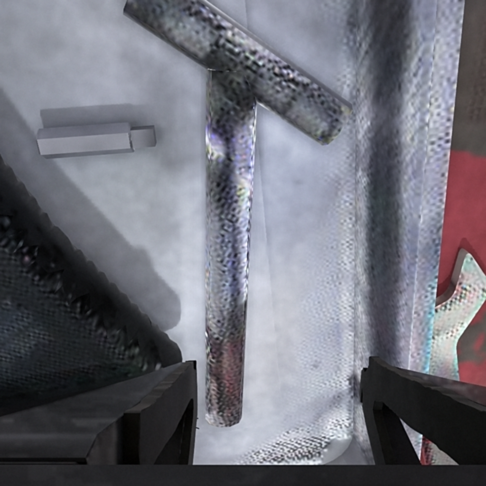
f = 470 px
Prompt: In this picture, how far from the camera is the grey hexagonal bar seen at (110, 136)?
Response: 16.5 cm

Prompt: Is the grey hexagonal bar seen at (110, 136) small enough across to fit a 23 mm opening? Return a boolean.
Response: true

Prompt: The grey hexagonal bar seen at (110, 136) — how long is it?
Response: 4.1 cm

